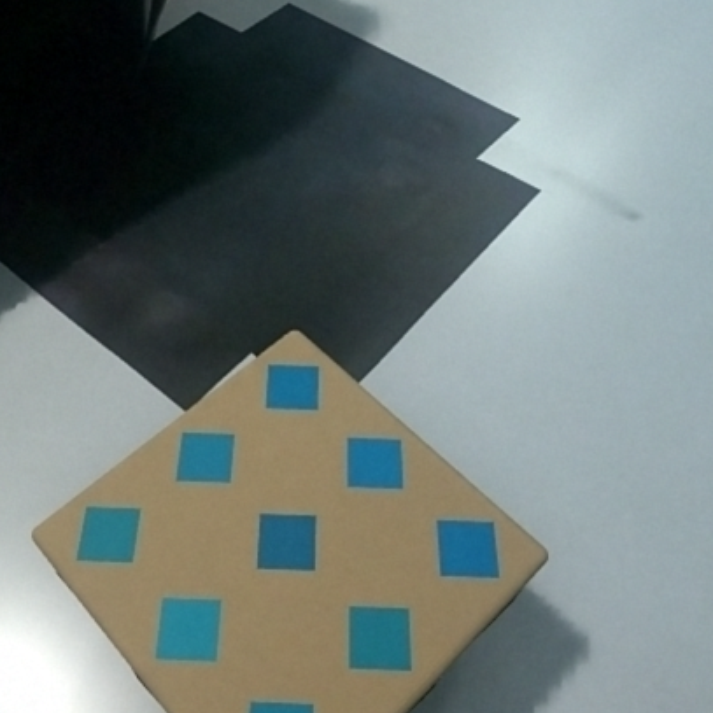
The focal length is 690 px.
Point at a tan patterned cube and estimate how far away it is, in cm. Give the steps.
Position in the image: (275, 547)
Endpoints: (157, 434), (416, 705)
Apparent size = √((416 − 157)² + (705 − 434)²) = 375 px
Real size ≈ 5.7 cm
Distance from the camera = focal length × real size / apparent size = 690 × 5.7 / 375 = 10.5 cm
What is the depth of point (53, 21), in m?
0.182
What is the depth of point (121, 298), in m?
0.200
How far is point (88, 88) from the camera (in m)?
0.207
